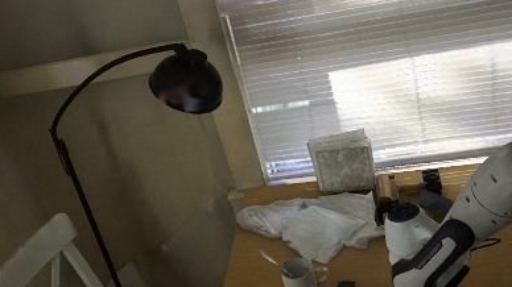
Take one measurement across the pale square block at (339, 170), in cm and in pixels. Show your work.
Actual size ≈ 15.2 cm
Edge pixels: (319, 173), (370, 167)
Apparent size = √((370 − 319)² + (173 − 167)²) = 51 px
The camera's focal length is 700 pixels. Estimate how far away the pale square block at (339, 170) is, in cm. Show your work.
Distance = focal length × actual size / apparent size = 700 × 15.2 / 51 = 208.6 cm
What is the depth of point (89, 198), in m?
2.561
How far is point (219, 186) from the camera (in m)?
2.422
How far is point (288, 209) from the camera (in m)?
2.124
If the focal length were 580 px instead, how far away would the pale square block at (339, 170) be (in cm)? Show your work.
Distance = focal length × actual size / apparent size = 580 × 15.2 / 51 = 172.9 cm
